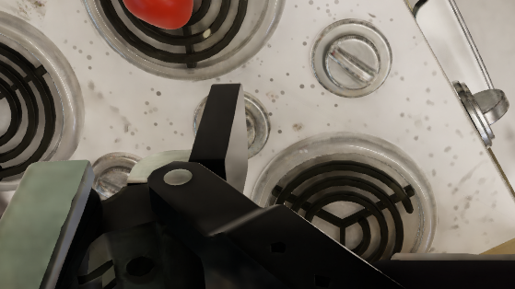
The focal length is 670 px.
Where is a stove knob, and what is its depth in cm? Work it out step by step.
Location: (356, 64)
Edges: (325, 62), (380, 62)
Size in pixels = 380 - 325 = 55 px
Actual size ≈ 3.5 cm
Depth = focal length × actual size / size in pixels = 670 × 3.5 / 55 = 42.6 cm
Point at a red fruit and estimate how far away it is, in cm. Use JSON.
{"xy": [168, 5], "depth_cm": 38.4}
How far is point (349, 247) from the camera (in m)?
0.494
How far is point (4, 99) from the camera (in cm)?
46.5
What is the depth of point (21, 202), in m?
0.102
